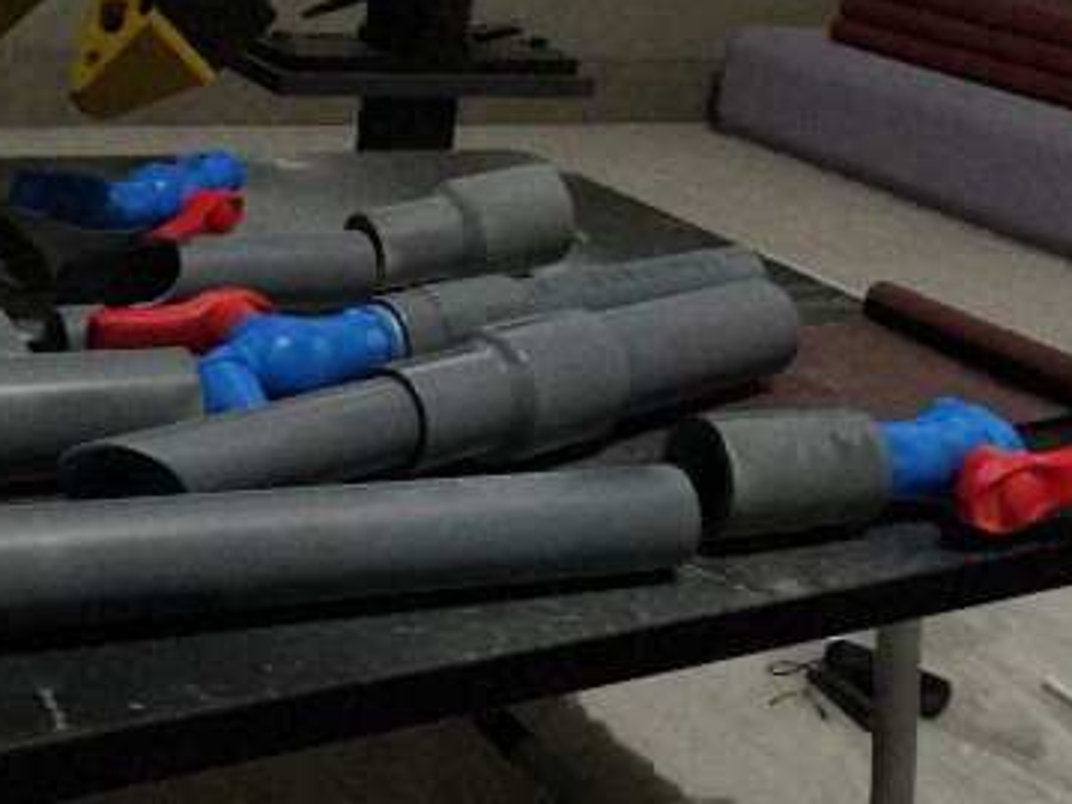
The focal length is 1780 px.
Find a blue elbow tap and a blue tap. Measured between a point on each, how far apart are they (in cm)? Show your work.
Blue elbow tap: pixel (138, 207), depth ≈ 68.0 cm
Blue tap: pixel (1001, 482), depth ≈ 50.1 cm
Gap in the image plane ≈ 28.8 cm
Depth gap = 68.0 - 50.1 = 17.9 cm
Straight-line distance = √(gap in the image plane² + depth gap²) = √(28.8² + 17.9²) = 33.9 cm
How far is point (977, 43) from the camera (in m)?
2.20
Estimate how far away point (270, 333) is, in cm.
52.4
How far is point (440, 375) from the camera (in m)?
0.49
